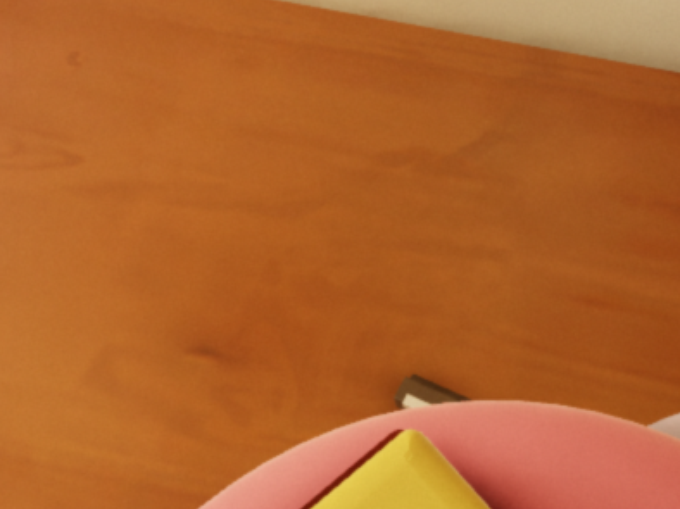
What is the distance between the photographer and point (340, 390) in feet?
1.340

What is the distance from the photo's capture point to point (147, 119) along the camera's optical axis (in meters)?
0.474

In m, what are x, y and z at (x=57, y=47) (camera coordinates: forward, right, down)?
(0.497, -0.125, -0.092)

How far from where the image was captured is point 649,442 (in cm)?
8.1

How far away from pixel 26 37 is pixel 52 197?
8.7 cm

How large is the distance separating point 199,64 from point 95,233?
0.089 metres

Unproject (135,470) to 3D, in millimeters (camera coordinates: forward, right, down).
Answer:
(404, -74, 78)

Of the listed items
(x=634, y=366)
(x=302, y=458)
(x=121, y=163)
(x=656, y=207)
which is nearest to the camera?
(x=302, y=458)

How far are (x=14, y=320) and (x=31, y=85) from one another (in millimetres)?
112

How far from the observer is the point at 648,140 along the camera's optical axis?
441mm

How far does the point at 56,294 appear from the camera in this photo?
44.1 centimetres

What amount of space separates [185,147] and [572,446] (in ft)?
1.307

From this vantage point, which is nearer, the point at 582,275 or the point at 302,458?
the point at 302,458

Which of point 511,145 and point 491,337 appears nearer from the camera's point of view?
point 491,337

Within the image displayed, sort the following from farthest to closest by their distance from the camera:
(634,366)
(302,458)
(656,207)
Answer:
1. (656,207)
2. (634,366)
3. (302,458)

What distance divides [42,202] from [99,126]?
0.134 ft

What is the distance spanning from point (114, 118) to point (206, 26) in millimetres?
59

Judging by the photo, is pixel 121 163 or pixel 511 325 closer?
pixel 511 325

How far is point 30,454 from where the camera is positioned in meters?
0.412

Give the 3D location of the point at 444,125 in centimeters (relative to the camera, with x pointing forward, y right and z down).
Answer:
(45.5, 4.3, -5.4)

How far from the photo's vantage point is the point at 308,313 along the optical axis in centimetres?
42.4

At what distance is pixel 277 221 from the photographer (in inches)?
17.47

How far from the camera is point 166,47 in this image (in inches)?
19.29
